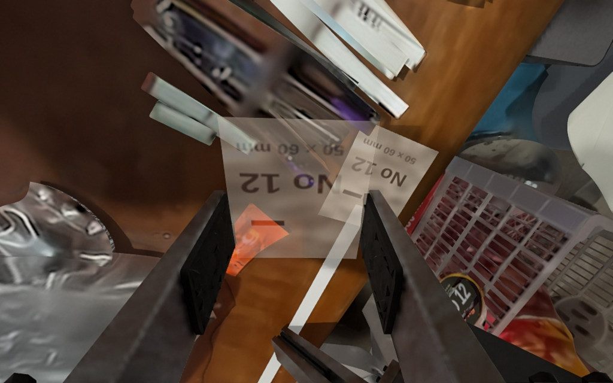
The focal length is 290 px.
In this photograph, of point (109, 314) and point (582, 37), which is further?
point (582, 37)

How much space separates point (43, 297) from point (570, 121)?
556mm

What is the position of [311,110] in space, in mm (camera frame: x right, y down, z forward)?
(2, -37, 131)

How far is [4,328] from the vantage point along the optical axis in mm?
123

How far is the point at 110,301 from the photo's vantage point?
0.152 meters

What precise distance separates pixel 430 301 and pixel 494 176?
0.476m

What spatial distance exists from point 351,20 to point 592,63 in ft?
1.183

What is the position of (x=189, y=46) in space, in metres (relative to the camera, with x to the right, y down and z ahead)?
(-0.046, -0.057, 0.112)

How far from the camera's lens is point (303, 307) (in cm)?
20.6

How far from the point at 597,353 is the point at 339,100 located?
0.736m

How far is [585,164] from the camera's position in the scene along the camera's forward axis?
1.391 feet

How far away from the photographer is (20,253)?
0.470ft

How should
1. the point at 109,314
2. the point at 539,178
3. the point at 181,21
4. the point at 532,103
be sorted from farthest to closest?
the point at 539,178
the point at 532,103
the point at 109,314
the point at 181,21

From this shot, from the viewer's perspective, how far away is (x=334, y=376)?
0.180 meters

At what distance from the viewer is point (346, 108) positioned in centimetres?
13.2

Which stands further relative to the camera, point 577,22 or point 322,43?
point 577,22

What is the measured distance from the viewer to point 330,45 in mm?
130

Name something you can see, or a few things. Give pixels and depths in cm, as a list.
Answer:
- printed translucent plastic sleeve (296, 200): 10.4 cm
- small pale bar (164, 95): 12.8 cm
- plastic crate (588, 329): 54.6 cm
